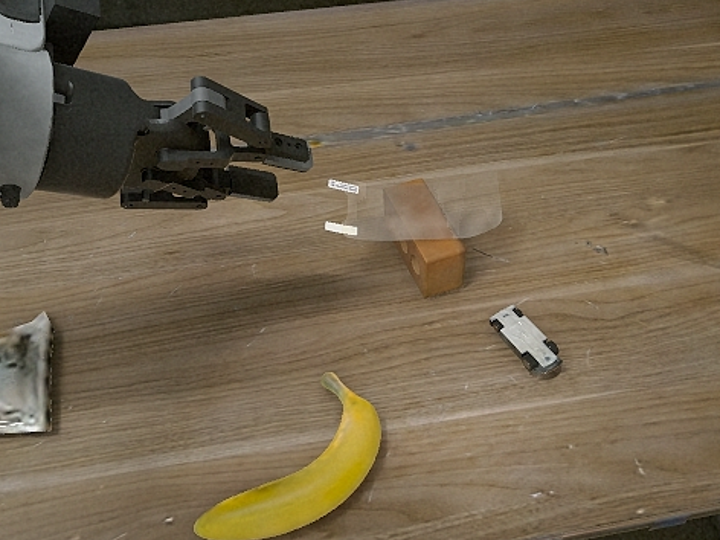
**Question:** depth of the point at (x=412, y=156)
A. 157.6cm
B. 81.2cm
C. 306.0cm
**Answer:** B

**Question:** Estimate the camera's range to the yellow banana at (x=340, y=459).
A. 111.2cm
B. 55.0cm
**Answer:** B

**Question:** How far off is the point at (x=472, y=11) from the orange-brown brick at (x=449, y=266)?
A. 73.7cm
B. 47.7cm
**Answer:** B

